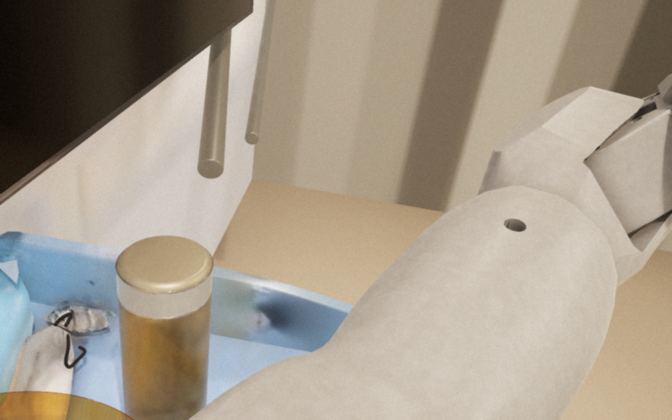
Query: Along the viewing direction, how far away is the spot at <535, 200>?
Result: 29.6 cm
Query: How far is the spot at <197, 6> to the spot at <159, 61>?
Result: 17.4 cm
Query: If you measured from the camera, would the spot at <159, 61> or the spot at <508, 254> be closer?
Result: the spot at <508, 254>
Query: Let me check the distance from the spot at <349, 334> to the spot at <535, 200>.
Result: 12.7 cm
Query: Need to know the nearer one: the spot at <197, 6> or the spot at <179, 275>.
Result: the spot at <179, 275>
